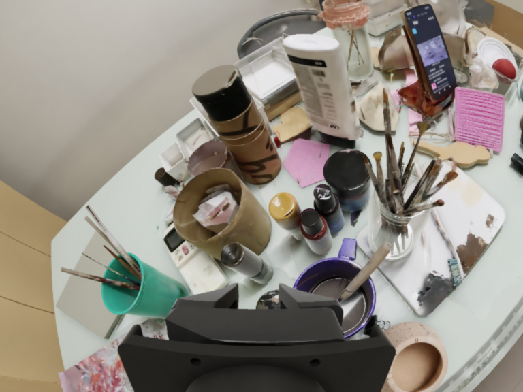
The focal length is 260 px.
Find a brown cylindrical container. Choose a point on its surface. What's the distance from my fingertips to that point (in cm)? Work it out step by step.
Where the fingertips would meet: pixel (258, 291), depth ≈ 17.8 cm
Brown cylindrical container: pixel (257, 235), depth ≈ 35.9 cm
Forward = object depth − fingertip depth = 35.9 − 17.8 = 18.1 cm
Right of the fingertips ≈ -0.3 cm
Down from the fingertips ≈ -1.3 cm
Distance = √(forward² + right² + down²) = √(18.1² + (-0.3)² + (-1.3)²) = 18.1 cm
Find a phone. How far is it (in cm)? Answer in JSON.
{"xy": [425, 30], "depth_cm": 29.7}
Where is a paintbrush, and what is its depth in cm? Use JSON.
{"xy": [385, 97], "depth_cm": 19.0}
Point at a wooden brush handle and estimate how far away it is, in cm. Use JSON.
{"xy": [375, 262], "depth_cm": 21.0}
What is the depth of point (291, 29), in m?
0.937
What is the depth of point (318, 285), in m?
0.293
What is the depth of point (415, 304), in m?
0.267
